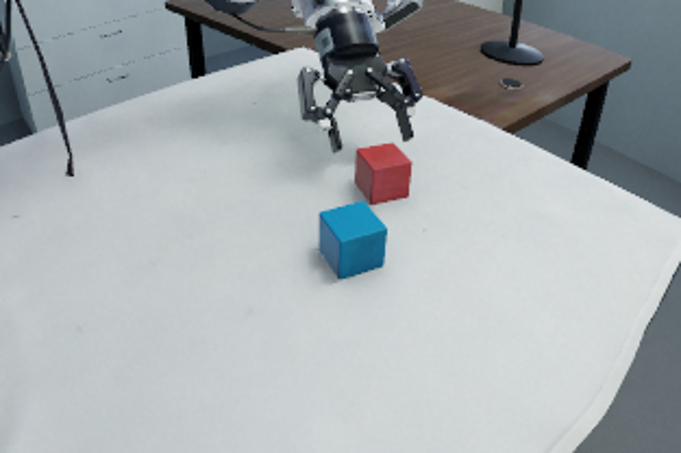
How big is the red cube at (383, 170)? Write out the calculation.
True span ≈ 6.9 cm
Opposite edges: (379, 143), (388, 202)
Apparent span = sqrt((388 - 379)^2 + (202 - 143)^2) = 60 px
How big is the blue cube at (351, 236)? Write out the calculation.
True span ≈ 6.7 cm
Opposite edges: (343, 207), (362, 274)
Apparent span = sqrt((362 - 343)^2 + (274 - 207)^2) = 70 px
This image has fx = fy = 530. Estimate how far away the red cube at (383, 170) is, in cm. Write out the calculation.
Depth = focal length * true span / apparent span = 530 * 6.9 / 60 = 61.0 cm
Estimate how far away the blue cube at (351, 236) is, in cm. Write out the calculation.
Depth = focal length * true span / apparent span = 530 * 6.7 / 70 = 50.7 cm
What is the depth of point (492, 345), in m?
0.427
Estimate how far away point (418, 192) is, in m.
0.622
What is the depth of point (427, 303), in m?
0.472
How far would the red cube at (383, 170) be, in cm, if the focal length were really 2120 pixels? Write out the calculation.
Depth = focal length * true span / apparent span = 2120 * 6.9 / 60 = 243.8 cm
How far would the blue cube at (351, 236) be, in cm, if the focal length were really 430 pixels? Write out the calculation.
Depth = focal length * true span / apparent span = 430 * 6.7 / 70 = 41.2 cm
